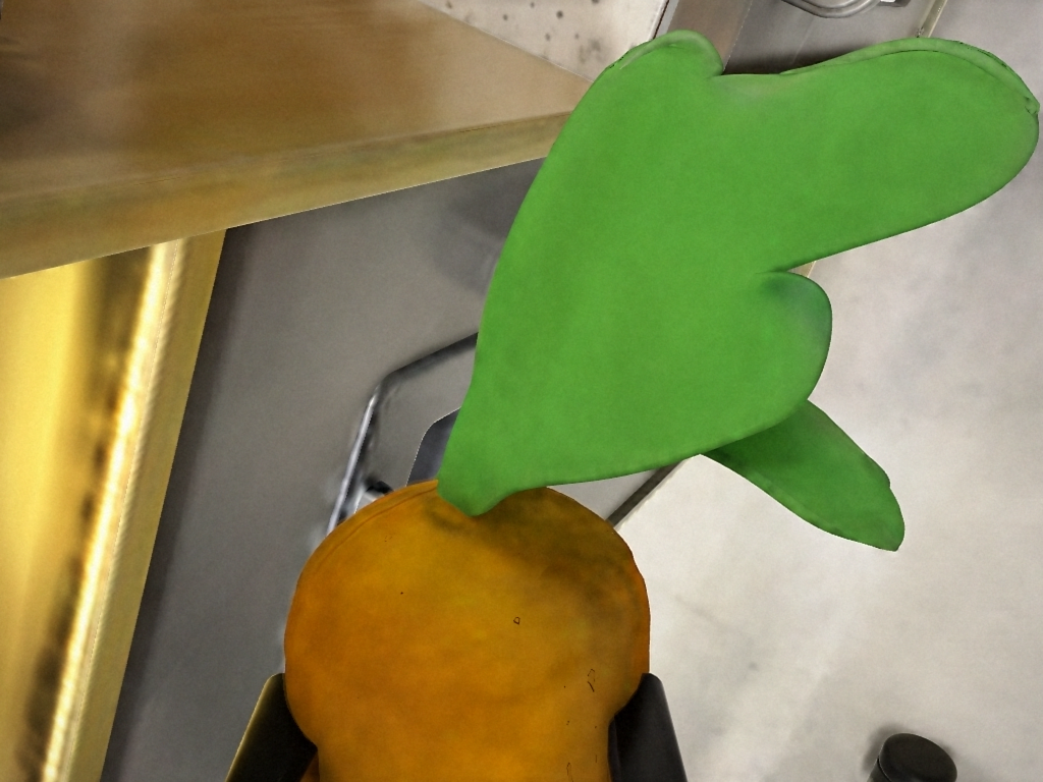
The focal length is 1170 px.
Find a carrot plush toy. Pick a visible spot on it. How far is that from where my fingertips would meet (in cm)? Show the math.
Where the fingertips would meet: at (471, 732), depth ≈ 14.0 cm
Carrot plush toy: at (470, 650), depth ≈ 11.7 cm
Ahead = object depth − fingertip depth = 11.7 − 14.0 = -2.3 cm
Right of the fingertips ≈ 0.1 cm
Down from the fingertips ≈ -1.5 cm
Distance = √(ahead² + right² + down²) = √((-2.3)² + 0.1² + (-1.5)²) = 2.7 cm
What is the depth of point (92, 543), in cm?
21.9
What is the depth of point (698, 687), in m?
1.052
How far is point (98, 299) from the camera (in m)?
0.201
